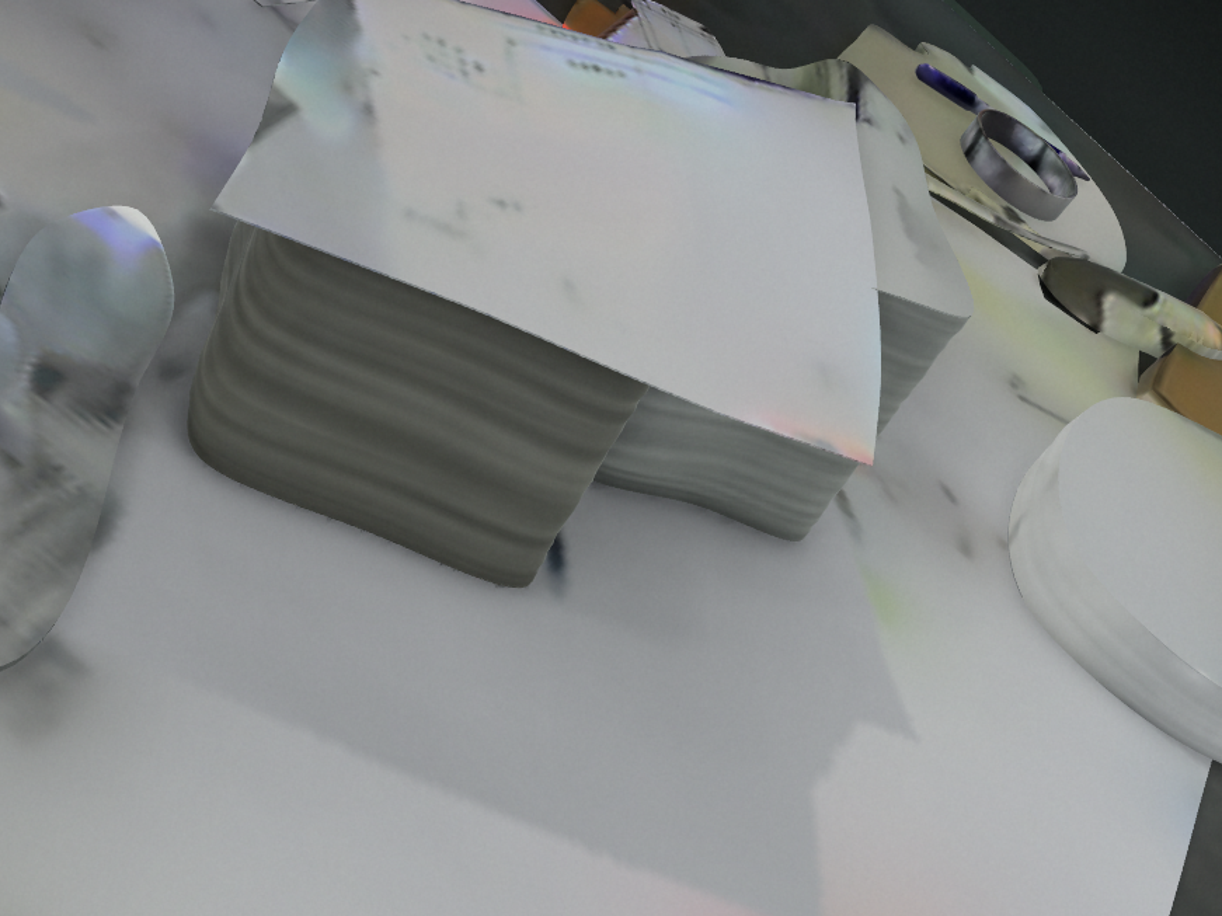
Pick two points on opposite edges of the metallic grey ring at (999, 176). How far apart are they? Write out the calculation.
Real span ≈ 8.0 cm
Opposite edges: (970, 124), (1067, 206)
Span in pixels = √((1067 − 970)² + (206 − 124)²) = 127 px
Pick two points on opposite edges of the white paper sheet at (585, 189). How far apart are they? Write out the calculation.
Real span ≈ 22.6 cm
Opposite edges: (272, 81), (875, 289)
Span in pixels = √((875 − 272)² + (289 − 81)²) = 638 px
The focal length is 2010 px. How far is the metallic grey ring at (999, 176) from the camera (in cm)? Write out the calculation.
Distance = focal length × real span ÷ span in pixels = 2010 × 8.0 ÷ 127 = 126.6 cm
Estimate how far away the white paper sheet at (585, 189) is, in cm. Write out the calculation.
Distance = focal length × real span ÷ span in pixels = 2010 × 22.6 ÷ 638 = 71.2 cm
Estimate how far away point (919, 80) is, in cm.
130.5
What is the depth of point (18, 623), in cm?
56.8
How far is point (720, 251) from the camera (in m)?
0.708
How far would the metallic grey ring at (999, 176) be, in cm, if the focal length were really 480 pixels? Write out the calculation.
Distance = focal length × real span ÷ span in pixels = 480 × 8.0 ÷ 127 = 30.2 cm
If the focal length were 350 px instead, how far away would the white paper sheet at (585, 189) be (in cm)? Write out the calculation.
Distance = focal length × real span ÷ span in pixels = 350 × 22.6 ÷ 638 = 12.4 cm
